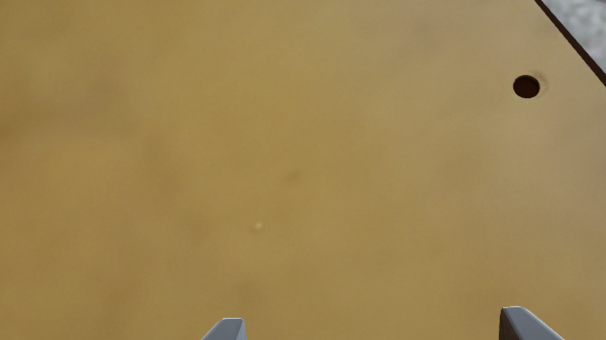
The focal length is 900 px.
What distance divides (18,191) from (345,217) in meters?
0.10

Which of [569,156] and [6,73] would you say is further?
[6,73]

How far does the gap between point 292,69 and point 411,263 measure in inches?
2.86

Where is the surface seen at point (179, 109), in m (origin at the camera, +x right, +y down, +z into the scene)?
(-0.038, -0.019, 0.280)

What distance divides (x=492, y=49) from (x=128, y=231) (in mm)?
124

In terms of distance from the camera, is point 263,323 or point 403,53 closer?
point 263,323

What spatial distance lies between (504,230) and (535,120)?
0.04 m

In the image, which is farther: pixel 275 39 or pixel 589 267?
pixel 275 39

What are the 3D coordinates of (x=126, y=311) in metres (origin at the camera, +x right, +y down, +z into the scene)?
(-0.049, 0.039, 0.254)

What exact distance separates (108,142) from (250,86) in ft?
0.15

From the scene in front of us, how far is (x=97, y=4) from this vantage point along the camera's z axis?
0.30 metres

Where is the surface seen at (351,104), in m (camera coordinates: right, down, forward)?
(0.015, -0.020, 0.276)

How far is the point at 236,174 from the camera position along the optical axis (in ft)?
0.88

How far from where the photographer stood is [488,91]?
0.27 meters

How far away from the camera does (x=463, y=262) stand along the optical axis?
25.3 cm

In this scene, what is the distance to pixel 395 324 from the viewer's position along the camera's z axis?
0.25 metres

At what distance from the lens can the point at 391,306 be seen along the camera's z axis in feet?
0.82

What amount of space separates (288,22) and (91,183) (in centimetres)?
8.0

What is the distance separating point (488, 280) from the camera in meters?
0.25

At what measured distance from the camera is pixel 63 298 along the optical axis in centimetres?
25.8

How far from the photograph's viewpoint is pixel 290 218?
0.860ft
